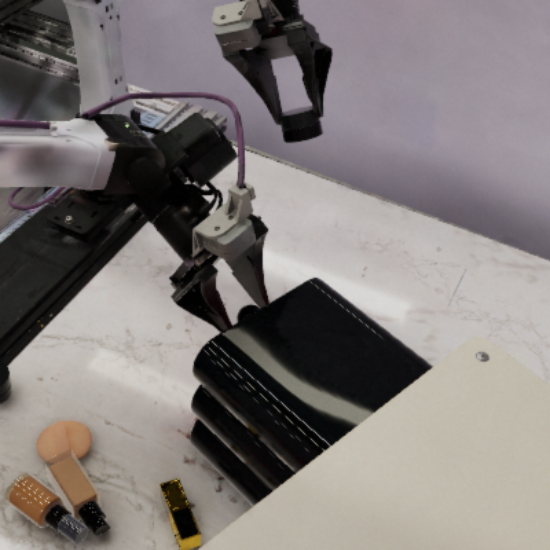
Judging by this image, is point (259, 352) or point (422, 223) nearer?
point (259, 352)

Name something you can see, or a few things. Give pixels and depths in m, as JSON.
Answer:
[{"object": "brown foundation bottle", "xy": [32, 503], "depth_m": 0.954}]

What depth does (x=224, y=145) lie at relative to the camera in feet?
3.17

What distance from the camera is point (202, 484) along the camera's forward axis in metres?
1.03

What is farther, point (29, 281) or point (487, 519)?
point (29, 281)

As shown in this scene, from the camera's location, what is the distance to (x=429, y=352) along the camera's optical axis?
1.21 metres

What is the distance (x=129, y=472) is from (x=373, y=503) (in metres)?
0.47

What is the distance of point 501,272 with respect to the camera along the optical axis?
4.393 ft

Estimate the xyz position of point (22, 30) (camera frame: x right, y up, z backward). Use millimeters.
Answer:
(-499, 483, -1751)

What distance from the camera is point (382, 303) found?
4.163 feet

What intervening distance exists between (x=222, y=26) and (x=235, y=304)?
1.506 feet

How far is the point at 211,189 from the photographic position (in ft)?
3.24

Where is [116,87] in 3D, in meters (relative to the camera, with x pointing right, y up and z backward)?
(-0.215, 0.255, -1.200)

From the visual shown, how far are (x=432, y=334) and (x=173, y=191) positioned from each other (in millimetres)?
459

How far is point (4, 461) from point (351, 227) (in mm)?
627

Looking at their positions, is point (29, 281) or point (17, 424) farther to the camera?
point (29, 281)

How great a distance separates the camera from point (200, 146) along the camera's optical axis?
951mm

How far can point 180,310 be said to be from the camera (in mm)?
1224
